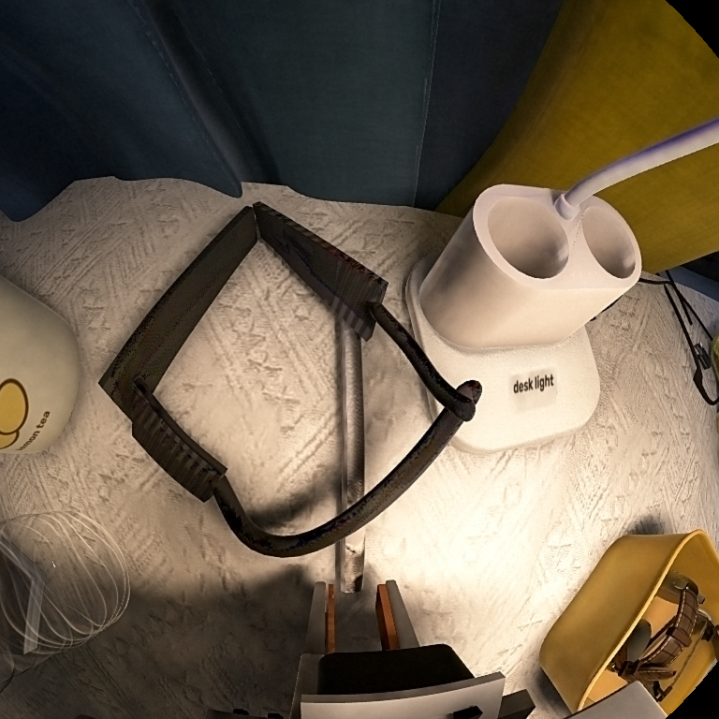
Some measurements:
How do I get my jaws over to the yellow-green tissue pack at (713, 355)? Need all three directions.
12.1 inches to the right, 3.6 inches up and 1.8 inches forward to reach the yellow-green tissue pack.
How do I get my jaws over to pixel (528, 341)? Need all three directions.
3.3 inches to the right, 3.9 inches up and 1.5 inches forward to reach pixel (528, 341).
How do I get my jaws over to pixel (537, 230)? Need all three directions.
2.8 inches to the right, 5.6 inches up and 0.4 inches forward to reach pixel (537, 230).
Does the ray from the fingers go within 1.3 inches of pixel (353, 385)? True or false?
False
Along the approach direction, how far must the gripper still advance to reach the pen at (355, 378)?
Close to 1.6 inches.
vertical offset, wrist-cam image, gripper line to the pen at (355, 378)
A correction of 3.2 inches up.
